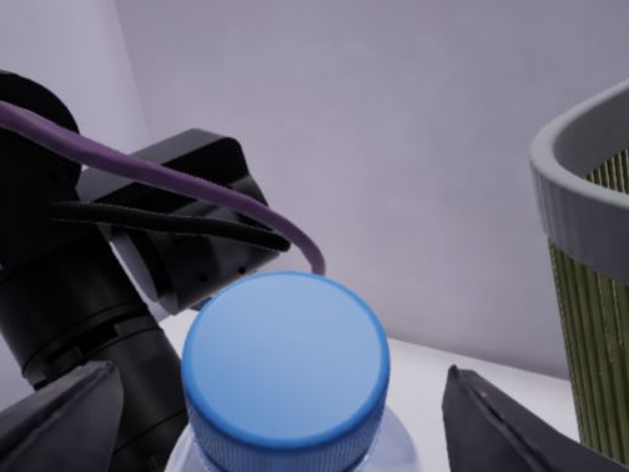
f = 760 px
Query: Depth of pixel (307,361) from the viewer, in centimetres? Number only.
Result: 11.5
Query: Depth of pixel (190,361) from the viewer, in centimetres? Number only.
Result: 11.4
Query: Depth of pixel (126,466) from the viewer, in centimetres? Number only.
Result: 28.5
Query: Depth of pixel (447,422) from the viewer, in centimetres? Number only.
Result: 14.4
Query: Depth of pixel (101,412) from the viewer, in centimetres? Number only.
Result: 13.5
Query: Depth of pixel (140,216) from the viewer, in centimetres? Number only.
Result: 29.1
